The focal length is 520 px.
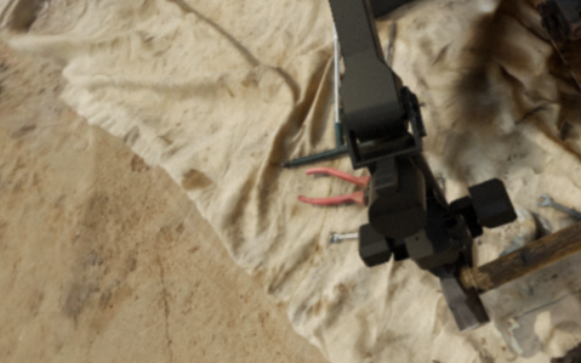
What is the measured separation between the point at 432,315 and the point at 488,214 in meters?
0.195

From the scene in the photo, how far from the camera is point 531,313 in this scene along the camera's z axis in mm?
679

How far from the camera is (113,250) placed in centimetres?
110.1

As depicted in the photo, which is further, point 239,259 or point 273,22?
point 273,22

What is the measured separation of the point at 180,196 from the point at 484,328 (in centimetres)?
59.6

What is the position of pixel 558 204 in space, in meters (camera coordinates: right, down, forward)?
(0.356, 0.030, 0.712)

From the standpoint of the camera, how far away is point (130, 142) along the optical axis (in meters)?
1.211

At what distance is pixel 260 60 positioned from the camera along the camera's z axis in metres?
1.149

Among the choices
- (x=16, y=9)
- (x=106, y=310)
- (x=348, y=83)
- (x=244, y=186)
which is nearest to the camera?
(x=348, y=83)

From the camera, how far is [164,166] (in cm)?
109.1

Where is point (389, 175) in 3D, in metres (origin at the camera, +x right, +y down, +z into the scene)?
(0.098, -0.006, 0.518)

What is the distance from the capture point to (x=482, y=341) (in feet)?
2.288

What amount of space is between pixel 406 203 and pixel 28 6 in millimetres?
1863

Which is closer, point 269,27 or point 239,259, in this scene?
point 239,259

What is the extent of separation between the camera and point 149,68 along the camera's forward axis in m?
1.321

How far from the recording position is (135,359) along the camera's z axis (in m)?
0.946

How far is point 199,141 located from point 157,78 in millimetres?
224
